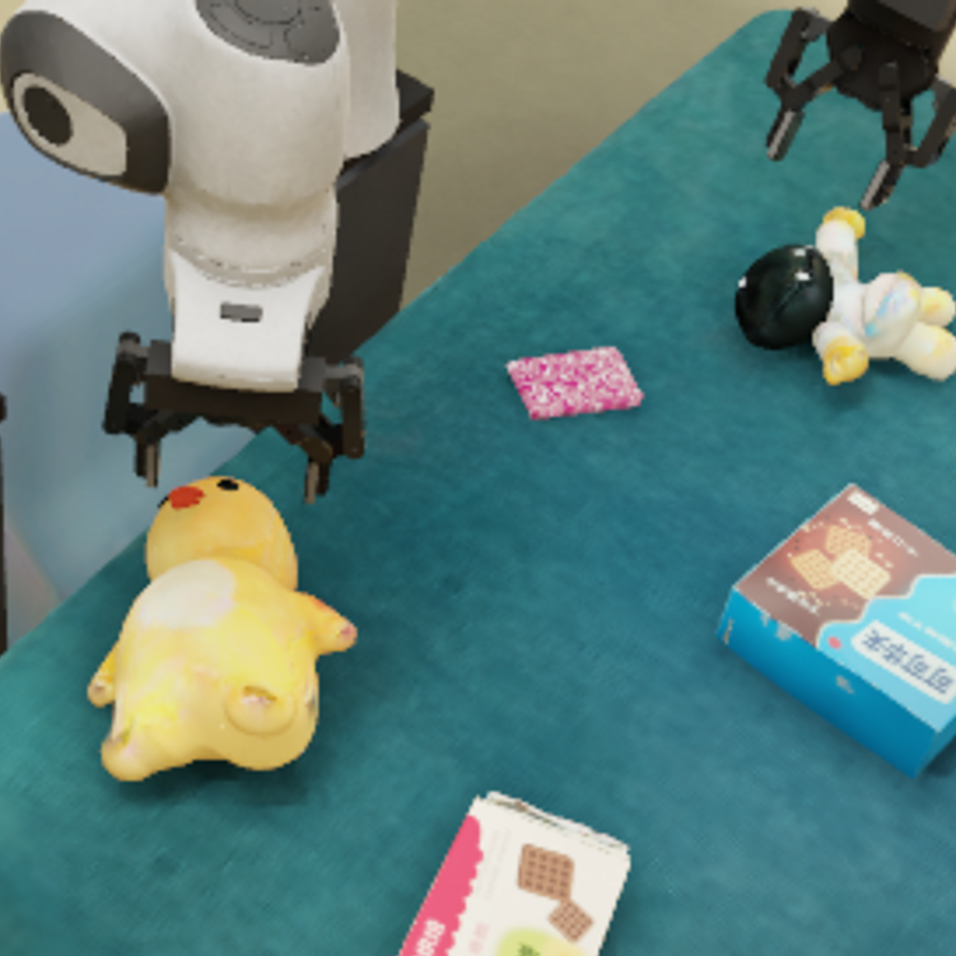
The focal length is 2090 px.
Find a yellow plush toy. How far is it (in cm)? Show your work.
Location: (239, 618)
Edges: (130, 611), (318, 683)
Span in pixels = √((318 − 130)² + (683 − 611)²) = 201 px
Actual span ≈ 12.1 cm
Distance from the camera = focal length × actual span / span in pixels = 2090 × 12.1 / 201 = 125.8 cm
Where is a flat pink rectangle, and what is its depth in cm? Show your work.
Location: (555, 386)
Edges: (521, 388), (630, 372)
Span in pixels = √((630 − 521)² + (388 − 372)²) = 110 px
Actual span ≈ 8.6 cm
Distance from the camera = focal length × actual span / span in pixels = 2090 × 8.6 / 110 = 163.4 cm
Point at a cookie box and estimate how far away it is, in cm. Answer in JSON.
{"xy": [891, 653], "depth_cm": 135.6}
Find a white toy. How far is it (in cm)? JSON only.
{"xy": [775, 285], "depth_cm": 156.8}
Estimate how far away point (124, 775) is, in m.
1.231
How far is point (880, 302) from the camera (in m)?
1.565
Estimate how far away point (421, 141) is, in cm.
174.3
